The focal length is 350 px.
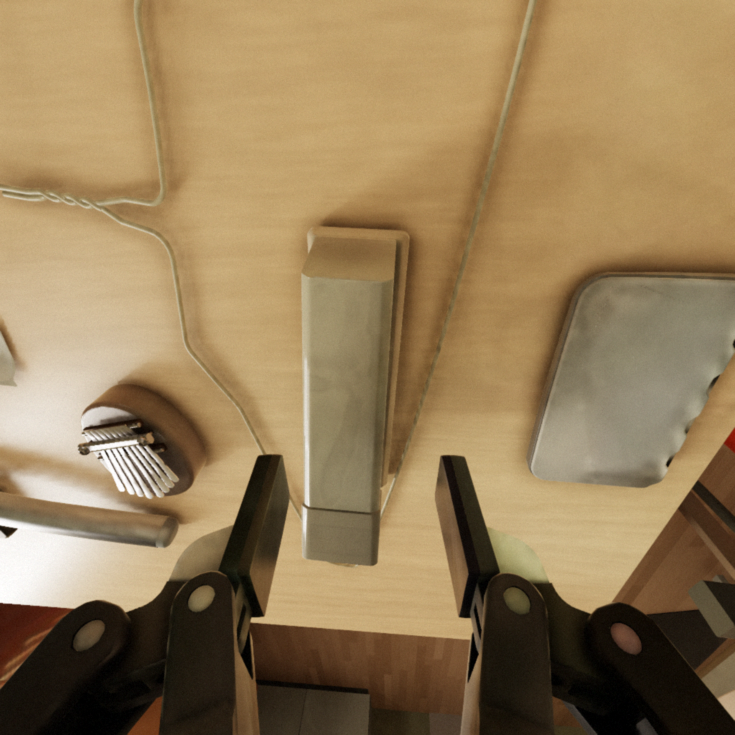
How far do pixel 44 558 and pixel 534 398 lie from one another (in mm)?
401

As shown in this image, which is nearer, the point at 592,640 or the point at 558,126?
the point at 592,640

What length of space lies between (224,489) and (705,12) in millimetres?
290

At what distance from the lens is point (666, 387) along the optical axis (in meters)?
0.149

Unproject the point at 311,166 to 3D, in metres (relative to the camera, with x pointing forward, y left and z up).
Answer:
(0.126, 0.020, 0.072)

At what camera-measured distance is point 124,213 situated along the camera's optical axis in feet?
0.457

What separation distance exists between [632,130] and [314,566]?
12.01 inches

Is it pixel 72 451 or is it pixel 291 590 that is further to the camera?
pixel 291 590

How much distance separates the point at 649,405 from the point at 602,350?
1.50 inches

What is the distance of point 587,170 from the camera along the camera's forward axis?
4.72 inches

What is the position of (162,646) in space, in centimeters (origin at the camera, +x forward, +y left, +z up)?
(7.0, 4.1, -5.6)

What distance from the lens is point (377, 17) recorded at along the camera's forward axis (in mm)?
104

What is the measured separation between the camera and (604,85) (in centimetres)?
10.8

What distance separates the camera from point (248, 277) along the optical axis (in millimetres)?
149

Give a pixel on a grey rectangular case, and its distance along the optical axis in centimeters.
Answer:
(628, 329), 13.9 centimeters

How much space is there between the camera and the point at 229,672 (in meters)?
0.062

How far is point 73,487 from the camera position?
9.38 inches

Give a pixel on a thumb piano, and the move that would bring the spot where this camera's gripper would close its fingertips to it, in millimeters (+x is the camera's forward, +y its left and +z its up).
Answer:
[147, 438], offset (53, 106, -1)

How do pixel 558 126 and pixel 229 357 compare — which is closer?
pixel 558 126

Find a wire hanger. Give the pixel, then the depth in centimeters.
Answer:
(8, 192), 13.3 centimeters
